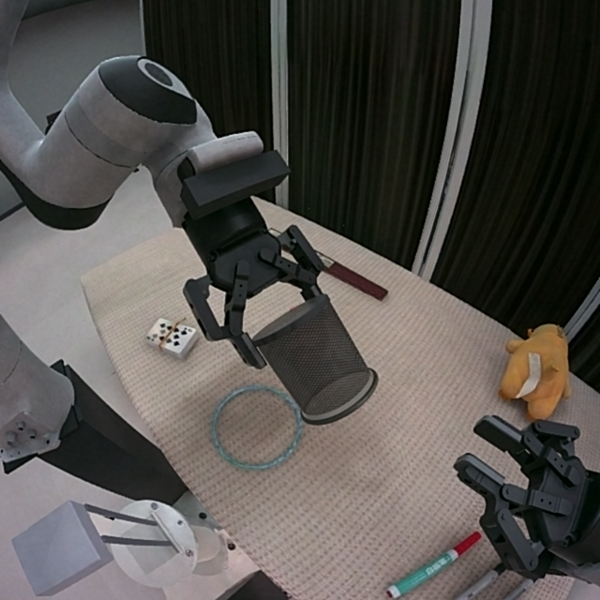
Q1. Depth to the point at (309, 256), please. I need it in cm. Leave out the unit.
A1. 31.0

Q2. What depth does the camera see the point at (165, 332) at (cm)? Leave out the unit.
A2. 48.5

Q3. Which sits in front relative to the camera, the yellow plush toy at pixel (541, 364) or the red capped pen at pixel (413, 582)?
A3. red capped pen

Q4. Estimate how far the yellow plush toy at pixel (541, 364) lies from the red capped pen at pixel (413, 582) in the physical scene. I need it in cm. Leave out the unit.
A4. 35.3

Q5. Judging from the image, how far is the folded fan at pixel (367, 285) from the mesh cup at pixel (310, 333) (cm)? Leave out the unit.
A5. 37.4

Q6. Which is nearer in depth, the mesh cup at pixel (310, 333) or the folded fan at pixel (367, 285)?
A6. mesh cup

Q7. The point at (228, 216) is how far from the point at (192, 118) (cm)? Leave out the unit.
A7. 10.0

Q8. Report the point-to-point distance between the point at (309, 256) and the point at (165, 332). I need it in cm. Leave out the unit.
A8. 32.4

